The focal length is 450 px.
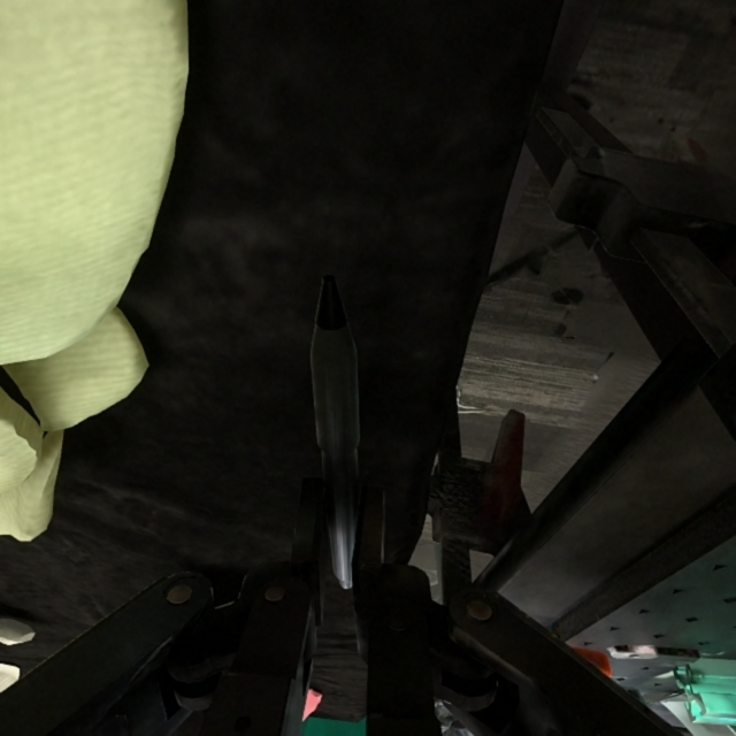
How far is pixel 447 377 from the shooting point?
13.6cm

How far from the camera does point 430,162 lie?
3.71 inches

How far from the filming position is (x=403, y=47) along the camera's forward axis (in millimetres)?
82

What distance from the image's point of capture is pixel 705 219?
148 millimetres

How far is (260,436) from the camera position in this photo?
158 mm

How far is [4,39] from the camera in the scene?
0.067 m

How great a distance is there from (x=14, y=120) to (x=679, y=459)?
0.202 m

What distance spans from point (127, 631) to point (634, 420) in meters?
0.164

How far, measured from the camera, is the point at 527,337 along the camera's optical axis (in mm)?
1233

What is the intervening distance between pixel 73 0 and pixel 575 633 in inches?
12.07

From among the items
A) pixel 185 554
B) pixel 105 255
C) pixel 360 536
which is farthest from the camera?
pixel 185 554

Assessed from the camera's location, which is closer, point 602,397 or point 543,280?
point 543,280

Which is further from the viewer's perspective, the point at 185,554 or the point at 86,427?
the point at 185,554

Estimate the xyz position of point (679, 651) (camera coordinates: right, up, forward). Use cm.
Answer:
(16.7, -15.3, 24.4)

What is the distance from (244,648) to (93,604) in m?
0.289

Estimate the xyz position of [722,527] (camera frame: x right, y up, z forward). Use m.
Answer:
(0.133, -0.060, 0.170)

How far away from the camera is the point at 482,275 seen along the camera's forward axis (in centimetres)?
11.2
